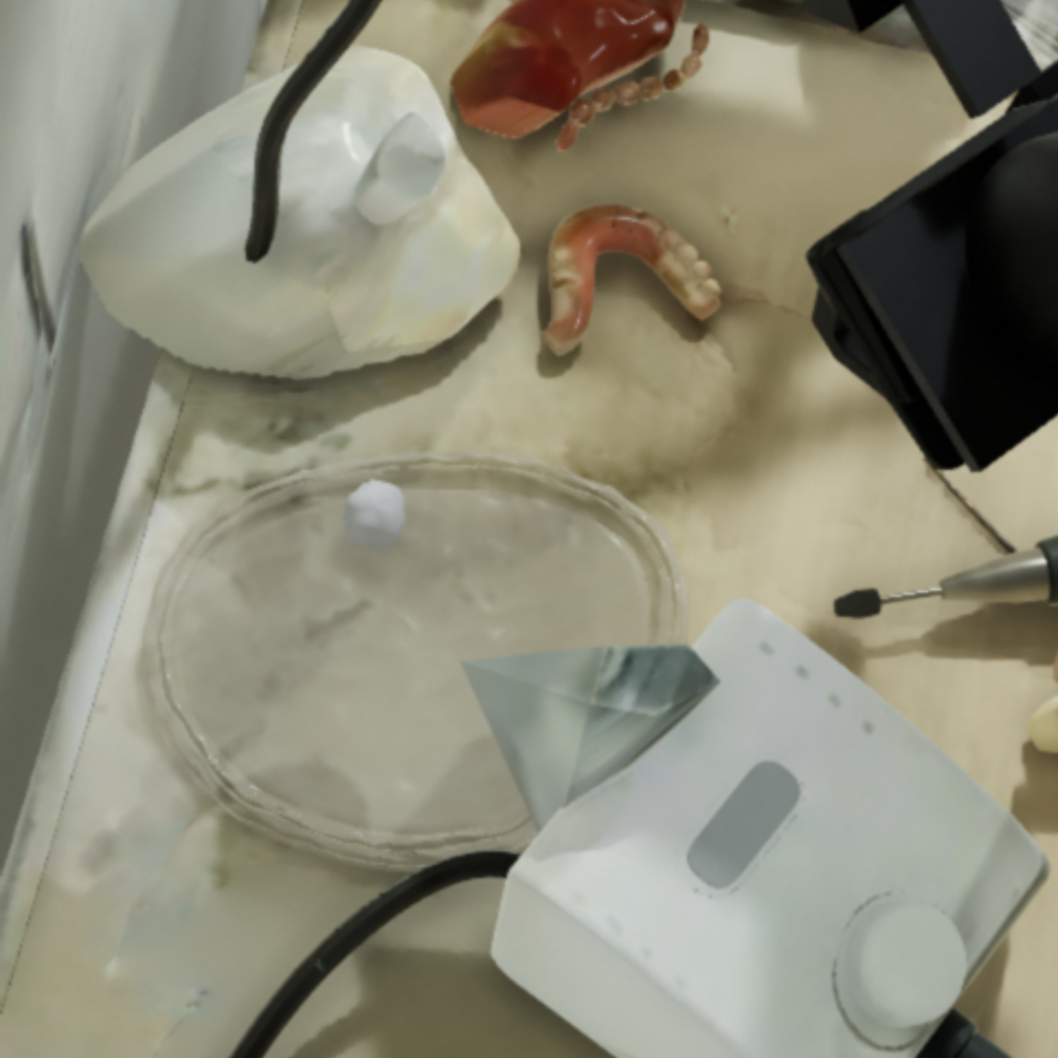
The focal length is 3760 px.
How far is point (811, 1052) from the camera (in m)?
0.970
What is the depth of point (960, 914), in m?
0.994
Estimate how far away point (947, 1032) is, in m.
1.010
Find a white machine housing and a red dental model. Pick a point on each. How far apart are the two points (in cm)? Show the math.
White machine housing: pixel (734, 848), depth ≈ 97.2 cm
Red dental model: pixel (569, 62), depth ≈ 111.7 cm
Difference in the image plane ≈ 23.2 cm
Depth difference = 111.7 − 97.2 = 14.5 cm
Distance = √(difference in the image plane² + depth difference²) = √(23.2² + 14.5²) = 27.4 cm
